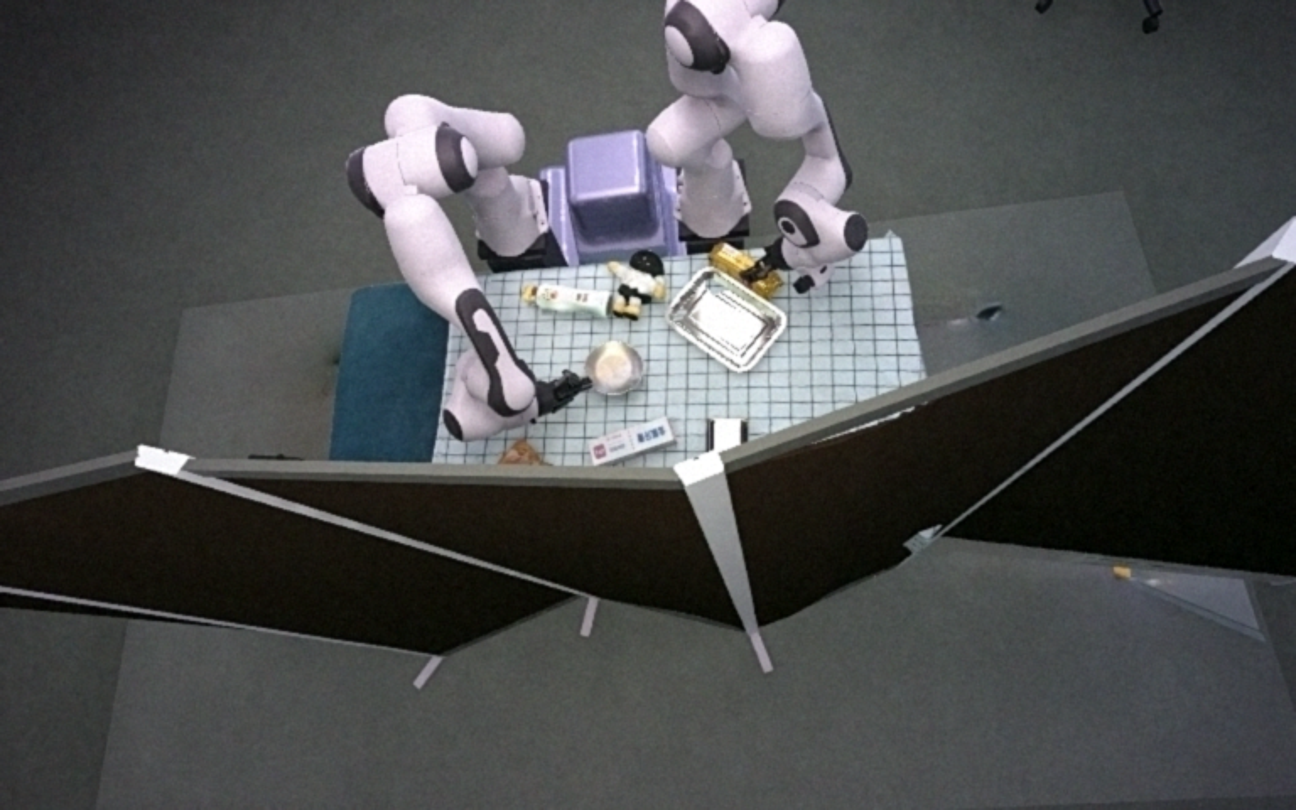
Does the round plate near <618, 375> measure less than 10 cm from side to side? (yes/no)
no
What's the actual width of the tray near <763, 321> (centimeters)?
about 25 cm
